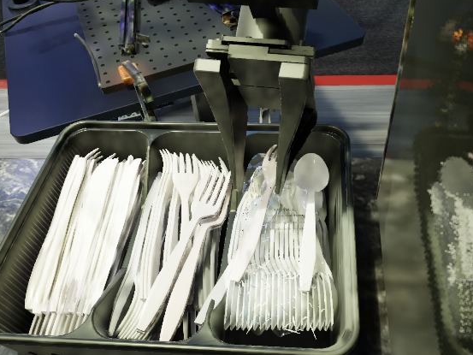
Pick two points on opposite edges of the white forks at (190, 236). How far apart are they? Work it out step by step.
True size: about 17.1 cm
Edges: (143, 334), (223, 169)
Apparent size = sqrt((223 - 143)^2 + (334 - 169)^2) = 183 px
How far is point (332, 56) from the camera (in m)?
2.058
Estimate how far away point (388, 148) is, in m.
0.432
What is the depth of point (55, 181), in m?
0.482
